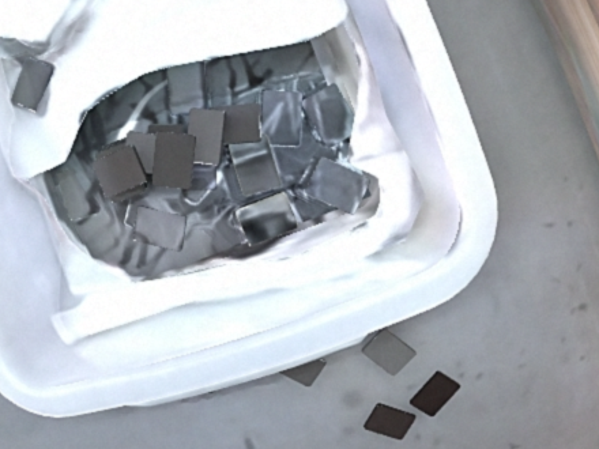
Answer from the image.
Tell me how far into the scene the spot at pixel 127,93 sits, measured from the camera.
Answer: 17.5 cm
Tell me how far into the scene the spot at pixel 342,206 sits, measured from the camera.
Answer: 17.5 cm
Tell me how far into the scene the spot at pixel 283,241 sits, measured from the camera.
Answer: 19.3 cm
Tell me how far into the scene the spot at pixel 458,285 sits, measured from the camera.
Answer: 13.5 cm
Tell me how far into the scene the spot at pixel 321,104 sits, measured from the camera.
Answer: 17.0 cm
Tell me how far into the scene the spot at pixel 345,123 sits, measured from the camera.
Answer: 17.1 cm
